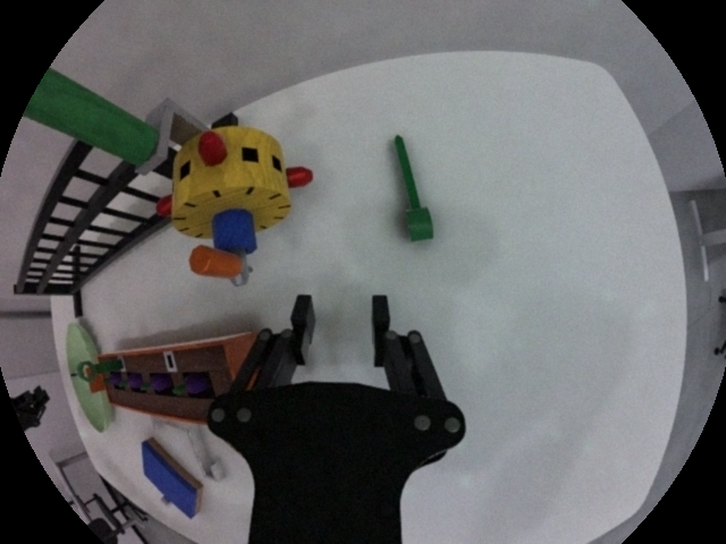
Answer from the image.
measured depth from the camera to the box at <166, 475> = 18cm
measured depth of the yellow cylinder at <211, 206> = 11cm
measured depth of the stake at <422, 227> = 15cm
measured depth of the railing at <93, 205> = 11cm
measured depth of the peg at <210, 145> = 8cm
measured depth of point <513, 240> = 16cm
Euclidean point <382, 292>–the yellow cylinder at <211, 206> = 12cm
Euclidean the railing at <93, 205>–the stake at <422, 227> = 24cm
